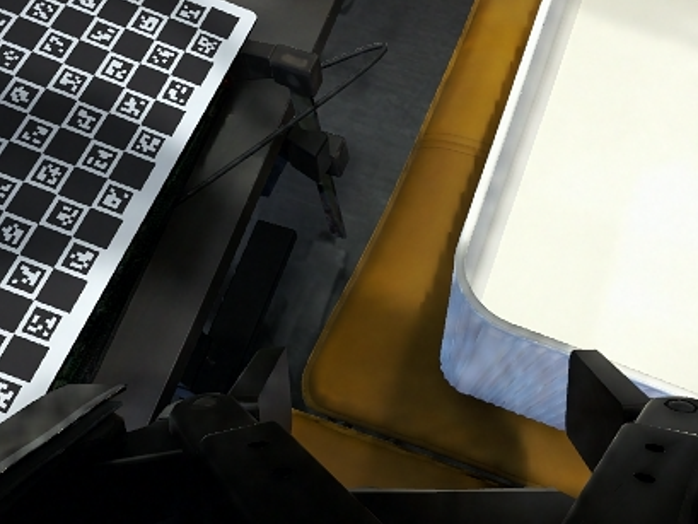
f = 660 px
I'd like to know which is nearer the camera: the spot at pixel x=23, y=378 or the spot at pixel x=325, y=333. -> the spot at pixel x=23, y=378
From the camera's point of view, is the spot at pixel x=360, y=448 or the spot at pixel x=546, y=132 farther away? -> the spot at pixel x=546, y=132
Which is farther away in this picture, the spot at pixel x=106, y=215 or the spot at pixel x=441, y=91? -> the spot at pixel x=441, y=91
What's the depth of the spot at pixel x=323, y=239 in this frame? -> 48.9 inches
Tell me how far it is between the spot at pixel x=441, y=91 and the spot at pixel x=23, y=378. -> 13.8 inches
